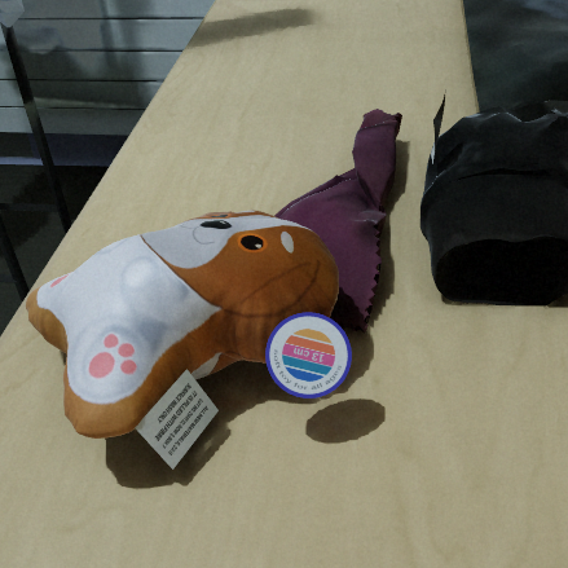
closer: the plush toy at (185, 286) or the black cloth at (488, 171) ... the plush toy
camera range to the surface at (469, 327) ... 12.9 inches
farther object (the surface at (361, 557) | the surface at (391, 93)) ... the surface at (391, 93)
the surface at (298, 448) depth (from camera) ... 10.8 inches
depth reading for the surface at (399, 330) ... 12.9 inches
the surface at (276, 4) distance from lens ... 27.8 inches
